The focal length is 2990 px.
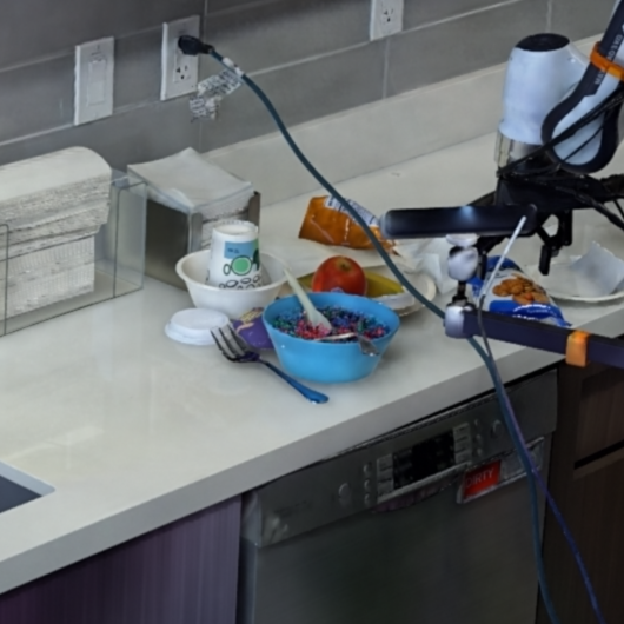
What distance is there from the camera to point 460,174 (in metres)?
4.560

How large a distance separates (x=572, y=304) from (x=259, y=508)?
0.677 meters

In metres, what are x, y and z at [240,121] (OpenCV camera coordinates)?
(-0.103, -0.275, 4.318)

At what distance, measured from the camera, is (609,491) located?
422.6 cm

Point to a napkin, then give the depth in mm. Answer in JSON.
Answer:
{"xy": [196, 188], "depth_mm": 4085}

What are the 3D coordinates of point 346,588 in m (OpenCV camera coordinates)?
(0.044, 0.352, 3.805)

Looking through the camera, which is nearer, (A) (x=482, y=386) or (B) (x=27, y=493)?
(B) (x=27, y=493)

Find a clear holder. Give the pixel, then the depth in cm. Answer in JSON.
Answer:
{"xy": [126, 213], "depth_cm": 398.9}

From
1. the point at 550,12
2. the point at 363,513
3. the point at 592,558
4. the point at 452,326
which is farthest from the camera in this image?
the point at 550,12

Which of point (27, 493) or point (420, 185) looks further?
point (420, 185)

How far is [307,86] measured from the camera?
14.460 feet

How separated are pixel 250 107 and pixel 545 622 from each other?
2.796 ft

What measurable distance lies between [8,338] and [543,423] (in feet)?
2.386

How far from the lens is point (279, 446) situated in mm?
3615

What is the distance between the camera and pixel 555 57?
3.845m

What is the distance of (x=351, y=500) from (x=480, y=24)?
46.49 inches

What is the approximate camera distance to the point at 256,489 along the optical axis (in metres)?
3.619

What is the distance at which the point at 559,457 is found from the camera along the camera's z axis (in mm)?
4104

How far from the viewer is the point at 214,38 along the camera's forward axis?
422.3 centimetres
